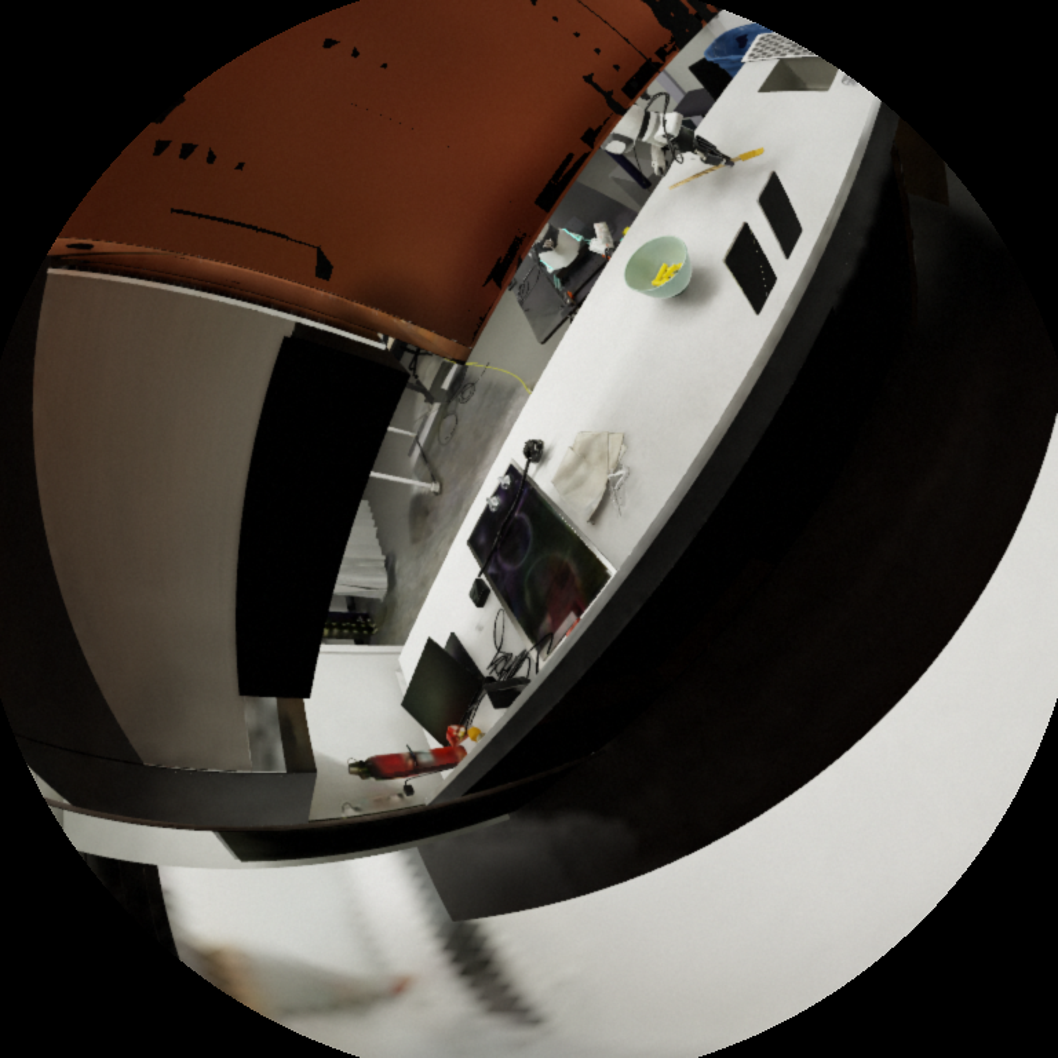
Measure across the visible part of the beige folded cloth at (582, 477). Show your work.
Actual span ≈ 18.2 cm
Endpoints: (570, 506), (603, 431)
Span in the image = √((603 - 570)² + (506 - 431)²) = 82 px
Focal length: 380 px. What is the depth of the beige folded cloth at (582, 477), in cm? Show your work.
Depth = focal length · actual span / span in the image = 380 · 18.2 / 82 = 84.3 cm
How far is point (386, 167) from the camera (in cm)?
16.6
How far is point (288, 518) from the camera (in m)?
0.286
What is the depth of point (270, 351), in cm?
20.5
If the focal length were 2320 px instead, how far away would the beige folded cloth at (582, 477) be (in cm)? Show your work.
Depth = focal length · actual span / span in the image = 2320 · 18.2 / 82 = 514.9 cm
